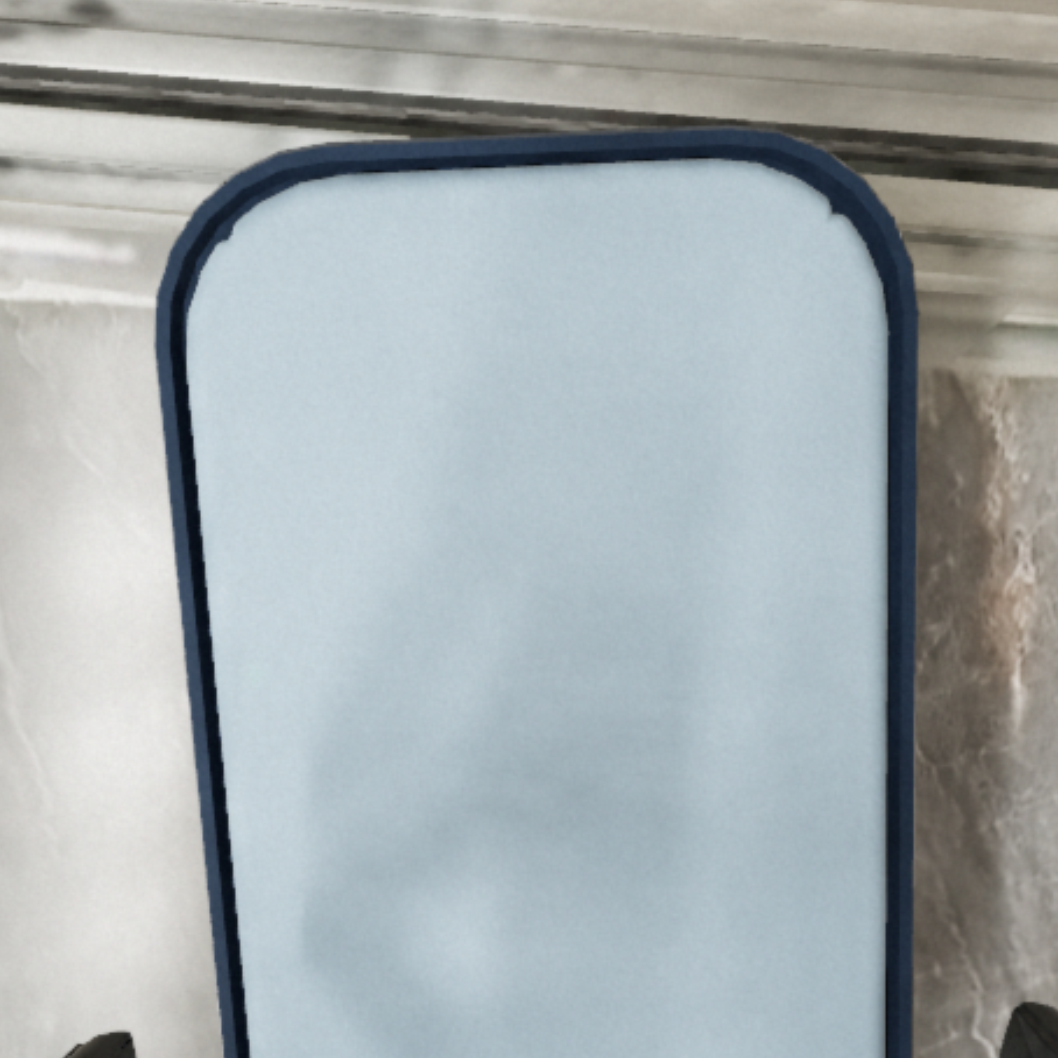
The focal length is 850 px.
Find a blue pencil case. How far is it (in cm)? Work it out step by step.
Position in the image: (562, 488)
Edge pixels: (184, 665), (915, 665)
Size in pixels = 915 − 184 = 731 px
Physical size ≈ 9.6 cm
Depth = focal length × physical size / size in pixels = 850 × 9.6 / 731 = 11.2 cm
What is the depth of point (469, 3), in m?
0.200
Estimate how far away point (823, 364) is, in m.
0.104
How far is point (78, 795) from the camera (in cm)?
17.3
